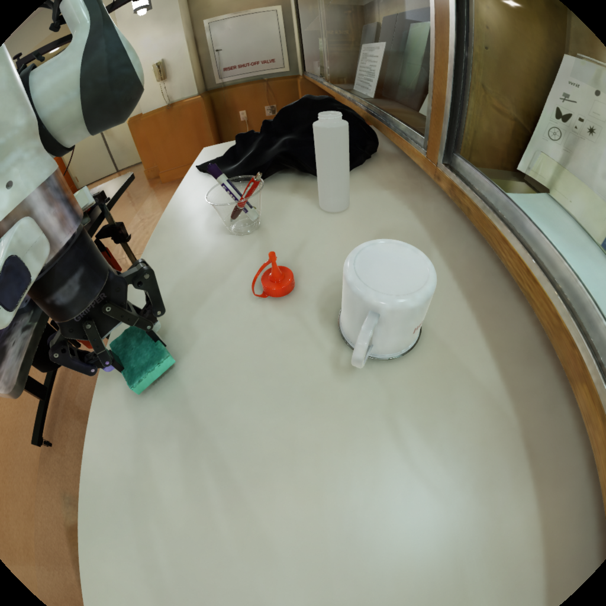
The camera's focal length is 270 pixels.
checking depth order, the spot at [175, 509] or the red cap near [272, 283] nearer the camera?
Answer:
The spot at [175, 509].
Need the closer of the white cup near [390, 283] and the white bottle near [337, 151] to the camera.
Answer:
The white cup.
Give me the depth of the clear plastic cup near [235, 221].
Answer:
15.7 in.
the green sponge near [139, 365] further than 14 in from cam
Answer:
Nope.
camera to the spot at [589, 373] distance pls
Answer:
4.9 in.
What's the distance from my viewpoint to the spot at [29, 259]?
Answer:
4.3 in.
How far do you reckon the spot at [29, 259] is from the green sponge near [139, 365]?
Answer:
7.0 in.
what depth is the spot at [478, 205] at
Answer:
10.3 in.
